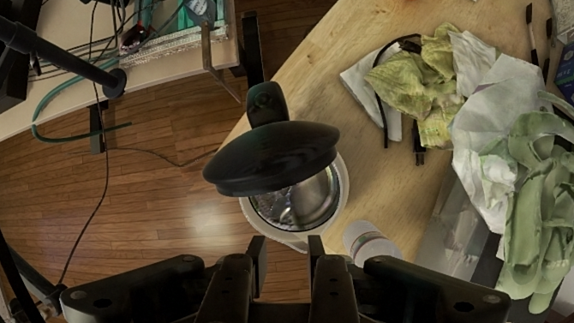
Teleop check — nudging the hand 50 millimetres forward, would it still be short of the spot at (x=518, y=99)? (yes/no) Yes.
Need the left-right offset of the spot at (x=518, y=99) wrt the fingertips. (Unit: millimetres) Estimate: 296 millimetres to the right.
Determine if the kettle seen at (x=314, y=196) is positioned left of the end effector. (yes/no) No.
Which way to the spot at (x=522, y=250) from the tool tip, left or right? Hmm, right.
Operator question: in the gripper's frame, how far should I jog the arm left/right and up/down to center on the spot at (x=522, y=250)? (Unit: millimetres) To line the gripper up with the spot at (x=522, y=250) in its own frame, it should move 243 millimetres to the right and 43 millimetres down.
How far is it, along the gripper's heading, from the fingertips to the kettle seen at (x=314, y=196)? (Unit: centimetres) About 28.4 centimetres along the axis.
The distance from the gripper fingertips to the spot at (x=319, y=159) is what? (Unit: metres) roughly 0.067 metres
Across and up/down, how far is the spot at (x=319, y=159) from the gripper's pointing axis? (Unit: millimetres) You'd move 20 millimetres to the right and 52 millimetres up.
